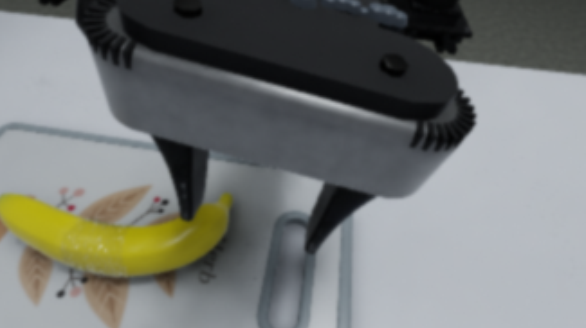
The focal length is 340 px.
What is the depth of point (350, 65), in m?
0.07
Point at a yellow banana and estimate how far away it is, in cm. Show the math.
Pixel: (74, 231)
Edge pixels: (14, 235), (223, 235)
Size in pixels = 223 - 14 = 209 px
True size ≈ 15.0 cm
Depth = focal length × true size / size in pixels = 340 × 15.0 / 209 = 24.4 cm
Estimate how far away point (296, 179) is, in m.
0.33
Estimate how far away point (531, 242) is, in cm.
31.1
